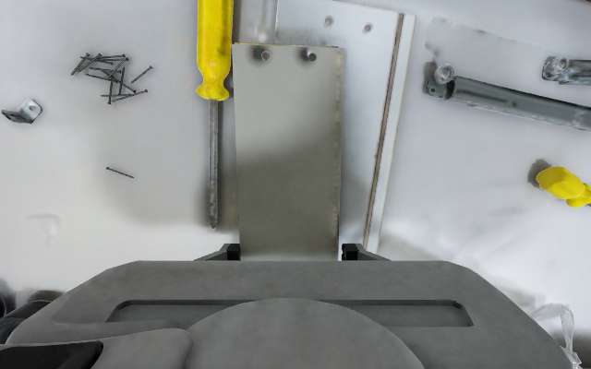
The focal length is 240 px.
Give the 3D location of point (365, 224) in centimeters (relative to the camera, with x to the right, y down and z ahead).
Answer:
(6.3, 3.6, 21.2)

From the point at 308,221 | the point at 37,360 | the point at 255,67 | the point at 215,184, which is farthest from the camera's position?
the point at 215,184

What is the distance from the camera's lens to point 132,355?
5.3 centimetres

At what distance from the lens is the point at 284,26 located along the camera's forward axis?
181 millimetres

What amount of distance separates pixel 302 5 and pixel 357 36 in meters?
0.048

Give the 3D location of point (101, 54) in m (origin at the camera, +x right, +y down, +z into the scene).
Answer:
(-0.149, -0.100, 0.181)

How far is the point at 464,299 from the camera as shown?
4.01 inches

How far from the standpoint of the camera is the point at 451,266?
0.429 feet

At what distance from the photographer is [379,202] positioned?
0.688 feet

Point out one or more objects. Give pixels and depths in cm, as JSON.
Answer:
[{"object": "small steel angle bracket", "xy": [26, 111], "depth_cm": 18.4}, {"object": "long yellow handled screwdriver", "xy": [219, 27], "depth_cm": 17.0}, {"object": "short yellow handled screwdriver", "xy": [559, 188], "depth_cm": 21.9}, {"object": "drawer slide", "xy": [566, 117], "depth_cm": 21.8}, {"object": "flat rectangular panel", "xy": [289, 135], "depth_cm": 16.9}]

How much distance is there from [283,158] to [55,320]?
134 mm

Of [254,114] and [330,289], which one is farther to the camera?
[254,114]

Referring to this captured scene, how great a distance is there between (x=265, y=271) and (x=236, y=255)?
5.5cm

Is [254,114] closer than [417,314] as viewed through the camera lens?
No

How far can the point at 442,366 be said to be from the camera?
7.1 centimetres

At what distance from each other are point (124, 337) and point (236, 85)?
0.482ft

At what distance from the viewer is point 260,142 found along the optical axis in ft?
0.552

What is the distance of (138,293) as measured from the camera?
0.347 feet
